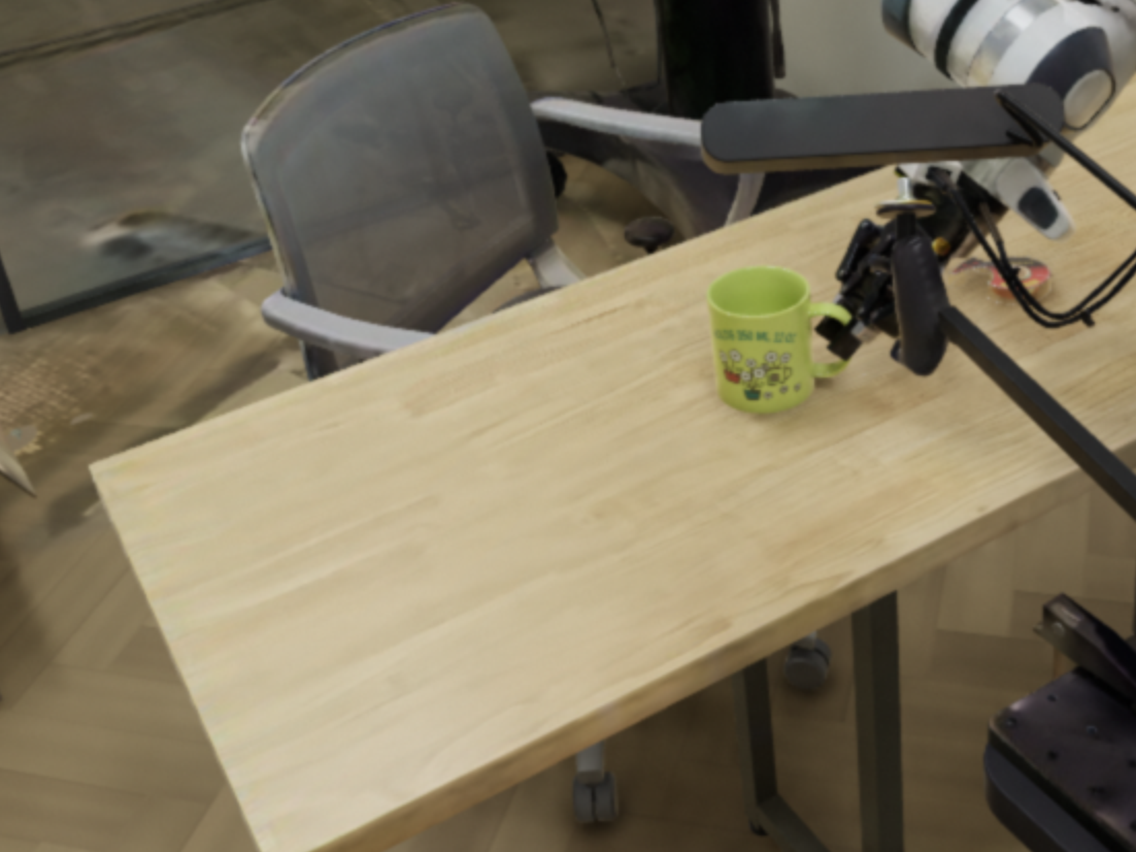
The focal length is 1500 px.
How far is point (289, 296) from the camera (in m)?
1.588
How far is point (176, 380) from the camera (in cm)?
274.0
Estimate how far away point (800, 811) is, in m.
1.728
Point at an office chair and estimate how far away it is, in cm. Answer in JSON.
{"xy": [427, 221], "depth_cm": 184.3}
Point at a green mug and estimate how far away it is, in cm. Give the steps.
Location: (747, 341)
Edges: (779, 266), (779, 412)
Span in pixels = 412 - 266 = 146 px
True span ≈ 12.4 cm
Distance = focal length * true span / span in pixels = 1500 * 12.4 / 146 = 127.4 cm
